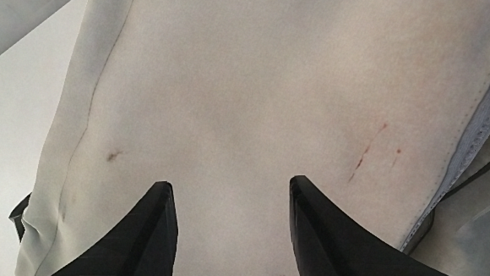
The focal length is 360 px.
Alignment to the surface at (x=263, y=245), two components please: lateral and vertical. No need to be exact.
Right: 2 cm / down: 7 cm
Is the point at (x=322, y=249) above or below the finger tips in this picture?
Below
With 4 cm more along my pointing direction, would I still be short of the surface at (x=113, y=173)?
Yes
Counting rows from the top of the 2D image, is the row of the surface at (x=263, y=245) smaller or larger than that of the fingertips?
Larger
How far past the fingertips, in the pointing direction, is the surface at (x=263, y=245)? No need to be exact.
5 cm
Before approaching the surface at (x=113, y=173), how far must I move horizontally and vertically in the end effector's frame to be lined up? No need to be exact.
Left: 7 cm / down: 4 cm
